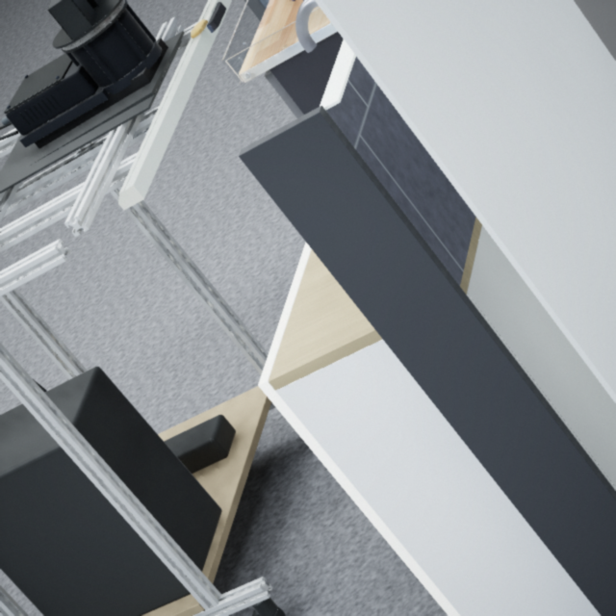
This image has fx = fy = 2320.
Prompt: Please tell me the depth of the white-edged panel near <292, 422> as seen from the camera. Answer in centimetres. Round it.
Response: 220

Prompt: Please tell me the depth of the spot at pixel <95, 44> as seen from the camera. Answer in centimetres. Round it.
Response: 269

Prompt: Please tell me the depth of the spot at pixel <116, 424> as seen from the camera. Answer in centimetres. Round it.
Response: 284

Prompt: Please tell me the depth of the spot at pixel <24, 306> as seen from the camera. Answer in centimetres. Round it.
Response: 316

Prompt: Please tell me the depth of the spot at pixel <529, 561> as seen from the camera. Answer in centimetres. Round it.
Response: 224

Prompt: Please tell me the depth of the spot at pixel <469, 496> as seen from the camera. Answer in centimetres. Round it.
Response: 221

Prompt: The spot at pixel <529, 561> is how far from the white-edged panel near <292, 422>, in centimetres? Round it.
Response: 27

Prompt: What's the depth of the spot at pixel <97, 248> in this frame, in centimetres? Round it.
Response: 432

